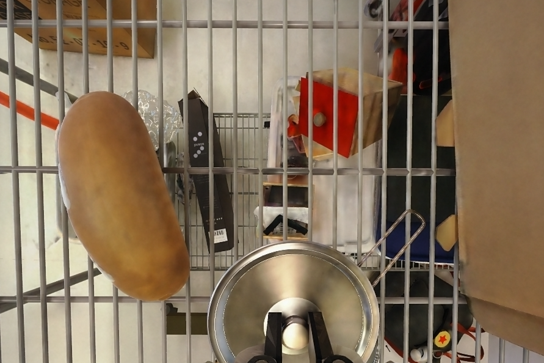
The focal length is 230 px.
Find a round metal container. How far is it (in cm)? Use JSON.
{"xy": [369, 253], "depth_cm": 15.7}
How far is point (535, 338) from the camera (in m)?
0.142
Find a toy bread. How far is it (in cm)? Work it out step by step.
Location: (106, 187)
Edge pixels: (83, 95), (150, 301)
Apparent span = sqrt((150 - 83)^2 + (301 - 95)^2) = 217 px
Actual span: about 12.6 cm
Distance = focal length * actual span / apparent span = 230 * 12.6 / 217 = 13.4 cm
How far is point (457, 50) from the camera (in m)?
0.172
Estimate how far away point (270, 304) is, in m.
0.127
